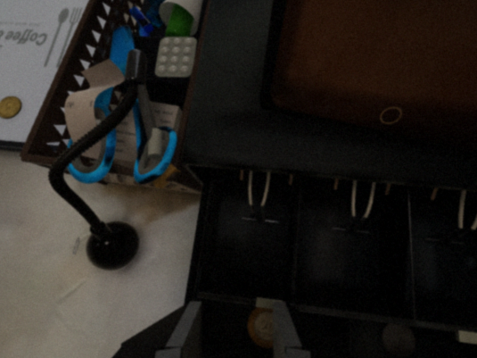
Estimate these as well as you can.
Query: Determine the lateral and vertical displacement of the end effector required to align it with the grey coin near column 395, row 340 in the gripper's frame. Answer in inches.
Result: right by 4.4 inches, then down by 1.5 inches
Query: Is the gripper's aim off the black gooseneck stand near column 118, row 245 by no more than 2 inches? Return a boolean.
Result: false
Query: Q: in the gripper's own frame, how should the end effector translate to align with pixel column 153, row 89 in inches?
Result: left by 3.3 inches, then up by 6.7 inches
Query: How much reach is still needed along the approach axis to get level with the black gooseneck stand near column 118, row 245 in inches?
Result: 3.4 inches
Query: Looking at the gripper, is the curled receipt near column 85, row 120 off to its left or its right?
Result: left
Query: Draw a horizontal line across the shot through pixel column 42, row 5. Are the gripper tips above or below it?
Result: below
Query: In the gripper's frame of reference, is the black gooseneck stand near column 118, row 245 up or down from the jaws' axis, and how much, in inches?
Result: up by 0.9 inches
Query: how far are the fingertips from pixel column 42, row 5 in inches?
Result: 16.4 inches
